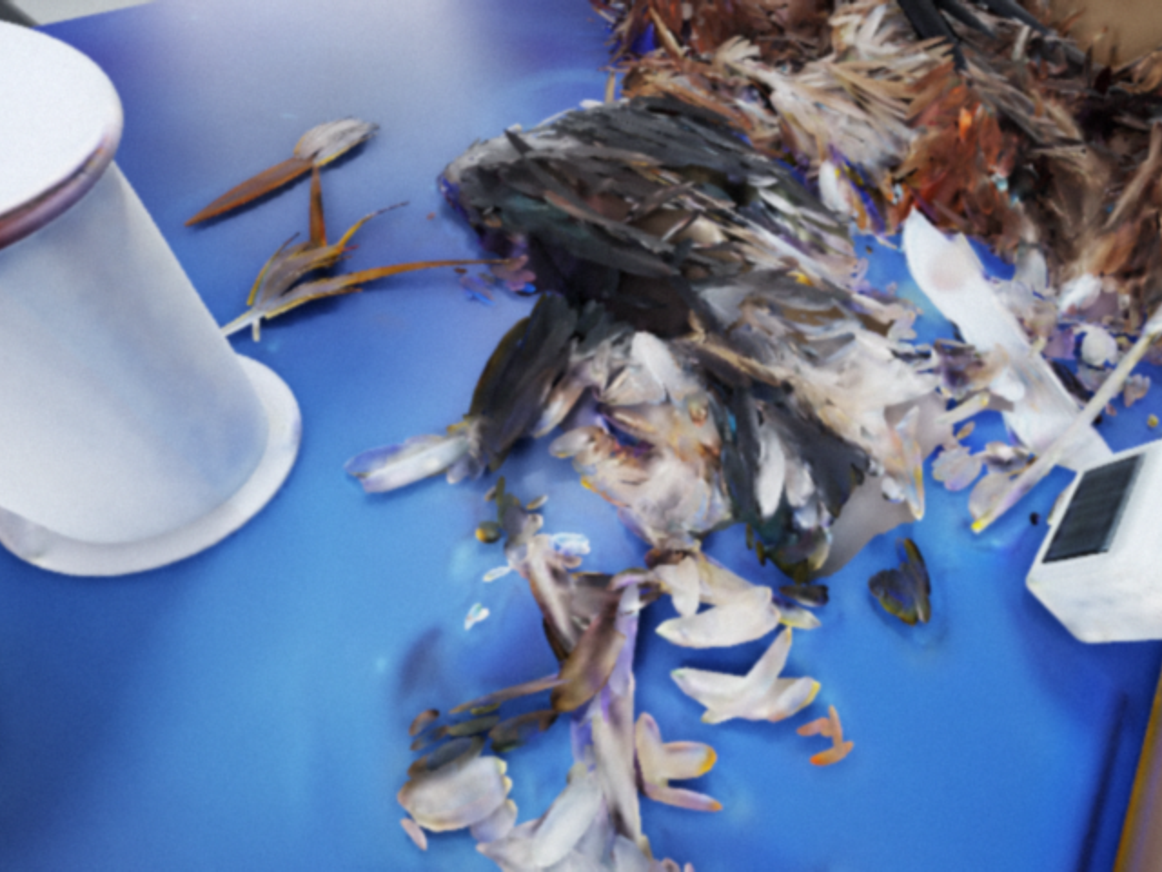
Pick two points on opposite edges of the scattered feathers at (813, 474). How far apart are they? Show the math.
Real span ≈ 12.5 cm
Edge pixels: (757, 311), (845, 564)
Span in pixels = √((845 - 757)² + (564 - 311)²) = 268 px
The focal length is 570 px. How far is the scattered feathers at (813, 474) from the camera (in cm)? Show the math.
Depth = focal length × real span / span in pixels = 570 × 12.5 / 268 = 26.6 cm
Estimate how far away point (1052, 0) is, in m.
0.452
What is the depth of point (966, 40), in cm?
39.6
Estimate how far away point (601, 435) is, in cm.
23.9
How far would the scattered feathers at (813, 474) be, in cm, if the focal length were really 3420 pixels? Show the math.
Depth = focal length × real span / span in pixels = 3420 × 12.5 / 268 = 159.5 cm
